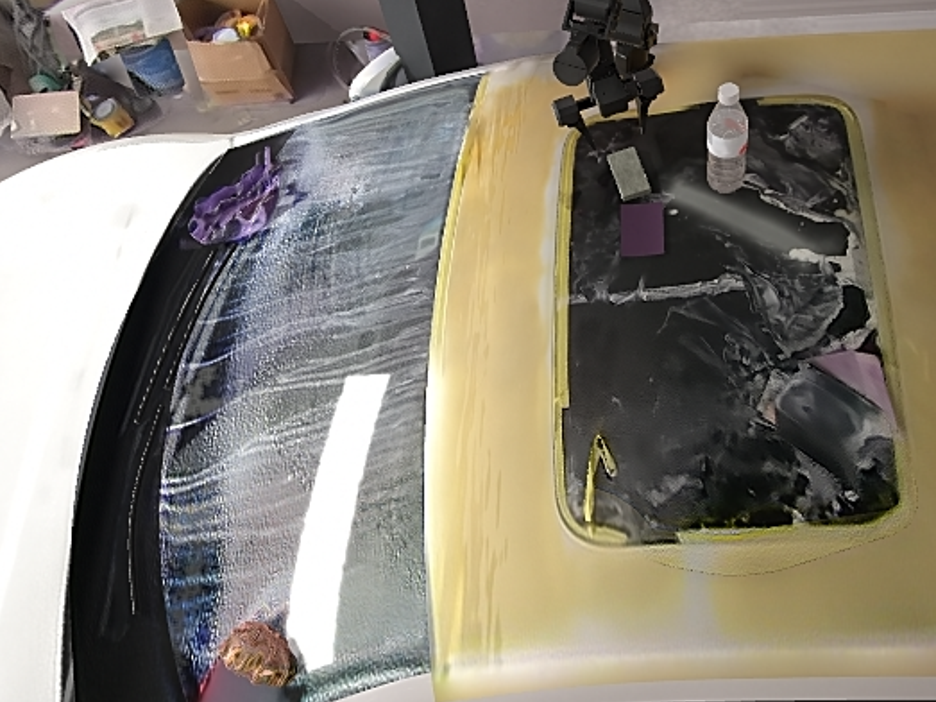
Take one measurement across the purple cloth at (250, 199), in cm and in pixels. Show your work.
Actual size ~ 26.7 cm
Edges: (198, 240), (282, 174)
Size in pixels = sqrt((282 - 198)**2 + (240 - 174)**2) = 107 px
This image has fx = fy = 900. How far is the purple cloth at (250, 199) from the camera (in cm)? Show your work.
Depth = focal length * actual size / size in pixels = 900 * 26.7 / 107 = 224.6 cm
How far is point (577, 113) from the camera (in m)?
1.508
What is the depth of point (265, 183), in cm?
213.3
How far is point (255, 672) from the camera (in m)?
1.499
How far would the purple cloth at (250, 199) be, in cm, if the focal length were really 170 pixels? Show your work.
Depth = focal length * actual size / size in pixels = 170 * 26.7 / 107 = 42.4 cm
